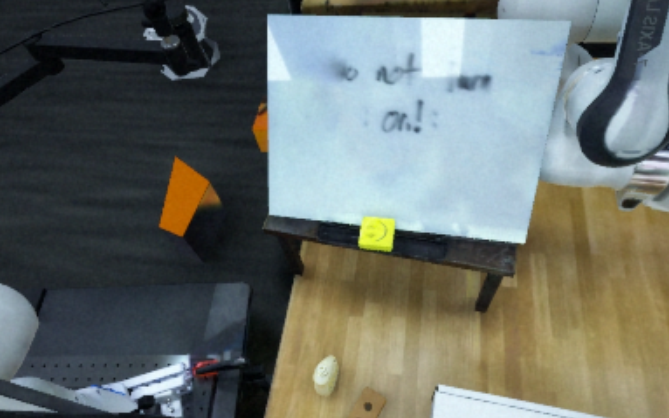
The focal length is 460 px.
The straight-line distance between the cream yellow bottle @ (325, 383) and the spot at pixel (493, 285) is 314 millimetres.
The whiteboard @ (416, 128) and the spot at pixel (512, 254) are 234 millimetres apart.
The yellow block @ (379, 235) and the brown wooden block @ (372, 415) sit about 311 millimetres from each other.
Measured point to point, the dark brown stand @ (482, 261) and the spot at pixel (514, 222) are 72 millimetres apart.
The brown wooden block @ (372, 415) has a depth from the camera of 747 millimetres.
Relative to the camera, the cream yellow bottle @ (325, 383) sits at a depth of 727 millimetres.
The z-distance from the camera to the spot at pixel (308, 361) is 820 millimetres.
The camera depth at the dark brown stand @ (482, 261) is 680 millimetres.
